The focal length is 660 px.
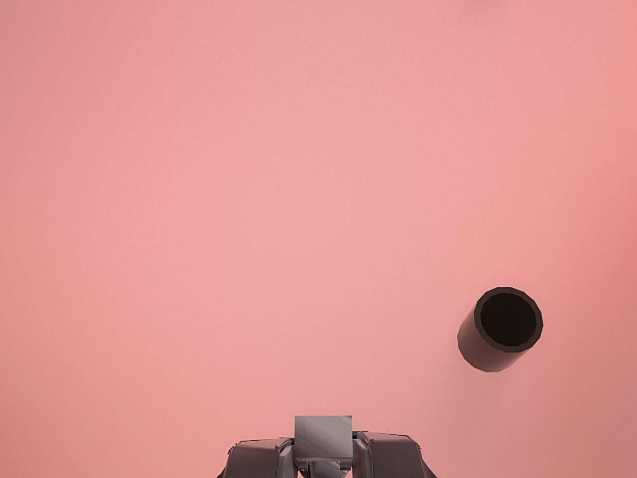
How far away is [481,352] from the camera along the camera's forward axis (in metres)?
0.144

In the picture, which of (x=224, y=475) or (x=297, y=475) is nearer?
(x=224, y=475)

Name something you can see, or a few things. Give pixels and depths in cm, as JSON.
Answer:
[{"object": "shiny dark grey block", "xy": [318, 452], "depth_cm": 11.3}, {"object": "black hollow cylinder", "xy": [480, 338], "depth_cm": 13.9}]

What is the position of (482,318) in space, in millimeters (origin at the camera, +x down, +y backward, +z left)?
(19, -158, -39)

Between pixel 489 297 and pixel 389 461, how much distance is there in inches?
2.48

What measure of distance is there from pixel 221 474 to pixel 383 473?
0.089 ft

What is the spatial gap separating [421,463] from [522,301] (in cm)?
6.5

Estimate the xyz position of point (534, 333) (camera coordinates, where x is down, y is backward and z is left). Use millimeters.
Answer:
(20, -139, -45)

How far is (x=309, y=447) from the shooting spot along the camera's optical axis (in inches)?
4.47

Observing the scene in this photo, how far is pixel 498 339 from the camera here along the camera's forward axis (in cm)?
15.6

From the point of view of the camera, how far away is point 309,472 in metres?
0.124

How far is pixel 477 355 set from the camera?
0.146 m

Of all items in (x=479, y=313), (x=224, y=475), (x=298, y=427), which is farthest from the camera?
(x=479, y=313)

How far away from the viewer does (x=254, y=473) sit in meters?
0.087

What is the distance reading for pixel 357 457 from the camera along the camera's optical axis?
10.7cm

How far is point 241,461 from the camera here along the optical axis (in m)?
0.090

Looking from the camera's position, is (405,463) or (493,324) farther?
(493,324)
